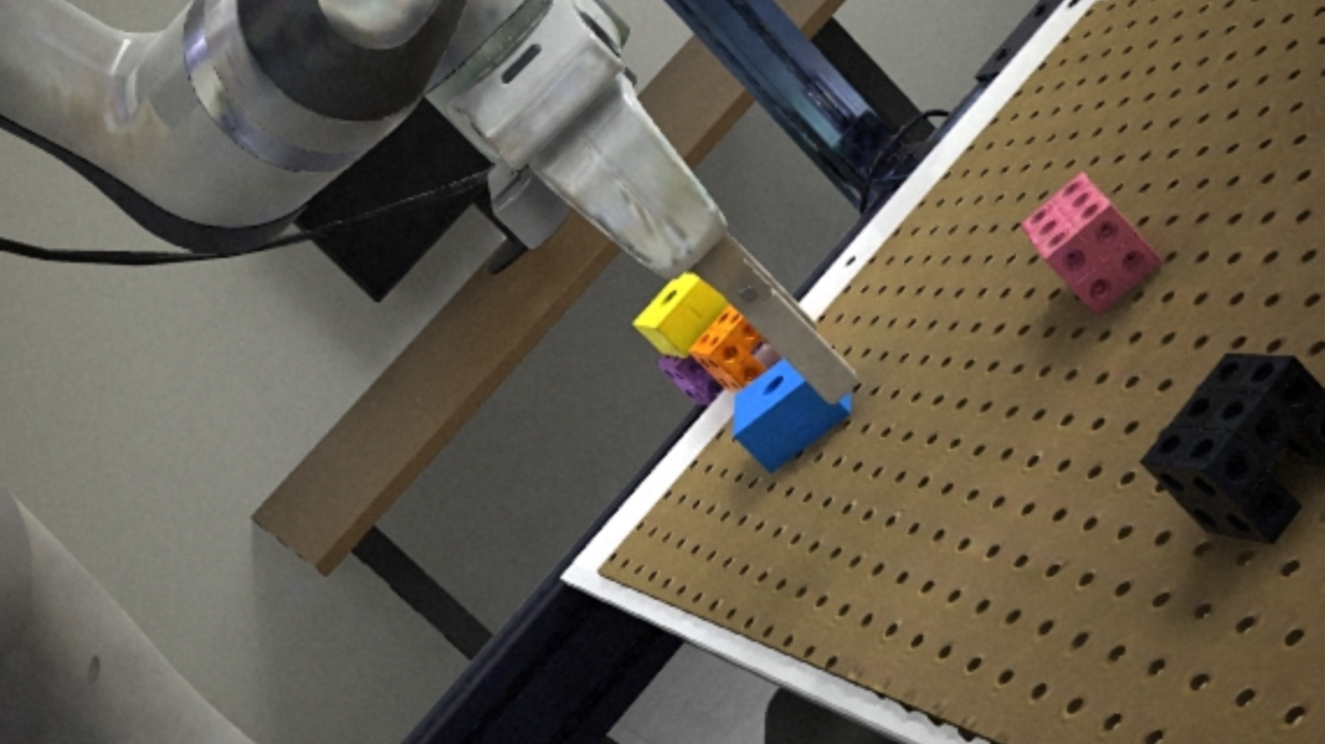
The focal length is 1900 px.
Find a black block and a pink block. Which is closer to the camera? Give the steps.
Black block: pixel (1195, 456), depth ≈ 68.2 cm
Pink block: pixel (1063, 231), depth ≈ 91.6 cm
Depths: 68.2 < 91.6
Closer: black block
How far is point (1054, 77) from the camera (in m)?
1.223
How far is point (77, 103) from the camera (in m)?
0.807
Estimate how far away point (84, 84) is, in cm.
81.1
